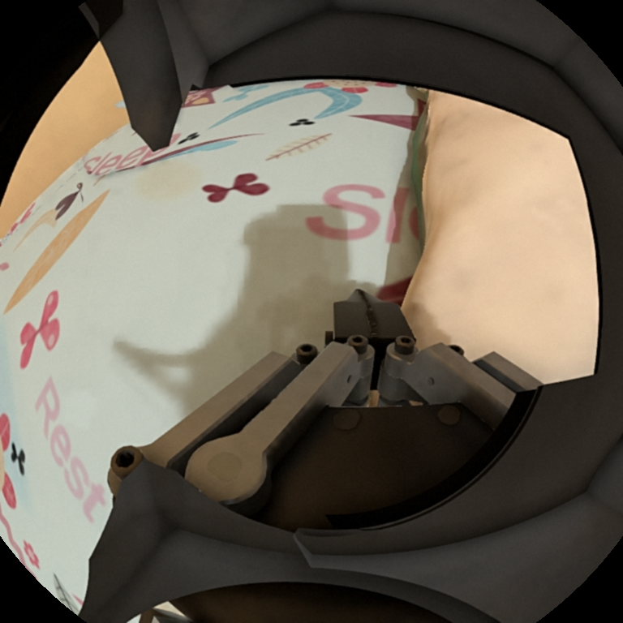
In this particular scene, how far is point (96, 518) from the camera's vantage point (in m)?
0.105

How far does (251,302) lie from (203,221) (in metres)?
0.095

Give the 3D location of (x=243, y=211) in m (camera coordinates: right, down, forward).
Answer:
(-0.056, -0.083, 0.204)

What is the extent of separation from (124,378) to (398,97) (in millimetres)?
496

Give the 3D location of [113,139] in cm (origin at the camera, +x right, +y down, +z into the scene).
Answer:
(-39.4, -34.2, 34.4)

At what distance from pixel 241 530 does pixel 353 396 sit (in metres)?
0.061

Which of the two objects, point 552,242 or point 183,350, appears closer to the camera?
point 552,242

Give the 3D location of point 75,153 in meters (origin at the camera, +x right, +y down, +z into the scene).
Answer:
(-0.754, -0.503, 0.492)

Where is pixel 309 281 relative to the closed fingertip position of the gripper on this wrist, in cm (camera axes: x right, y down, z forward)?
(-2.5, -1.1, 3.7)

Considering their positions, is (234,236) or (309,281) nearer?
(309,281)

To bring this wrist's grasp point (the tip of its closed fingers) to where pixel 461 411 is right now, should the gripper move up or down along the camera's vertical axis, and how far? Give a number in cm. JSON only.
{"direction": "down", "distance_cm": 2.9}

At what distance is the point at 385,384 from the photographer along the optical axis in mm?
70

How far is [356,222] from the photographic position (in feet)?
0.626

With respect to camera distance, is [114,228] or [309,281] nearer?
[309,281]

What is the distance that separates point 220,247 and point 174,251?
0.138 feet

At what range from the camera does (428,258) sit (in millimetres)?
117

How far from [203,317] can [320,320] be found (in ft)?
0.256

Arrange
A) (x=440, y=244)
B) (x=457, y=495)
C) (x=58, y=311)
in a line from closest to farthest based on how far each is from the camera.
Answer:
1. (x=457, y=495)
2. (x=440, y=244)
3. (x=58, y=311)

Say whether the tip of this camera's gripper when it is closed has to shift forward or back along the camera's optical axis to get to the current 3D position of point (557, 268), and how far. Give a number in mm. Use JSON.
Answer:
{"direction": "back", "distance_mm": 67}

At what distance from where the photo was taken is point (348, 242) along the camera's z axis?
0.183m

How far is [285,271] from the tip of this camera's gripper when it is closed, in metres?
0.061

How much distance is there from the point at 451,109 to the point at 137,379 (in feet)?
1.084

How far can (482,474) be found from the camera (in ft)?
0.037

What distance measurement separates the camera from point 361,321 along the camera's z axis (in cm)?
8.3

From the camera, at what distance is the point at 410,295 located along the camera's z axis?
124 mm

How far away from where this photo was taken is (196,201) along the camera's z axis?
8.53 inches

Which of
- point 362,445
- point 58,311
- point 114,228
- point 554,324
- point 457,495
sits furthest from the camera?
point 114,228
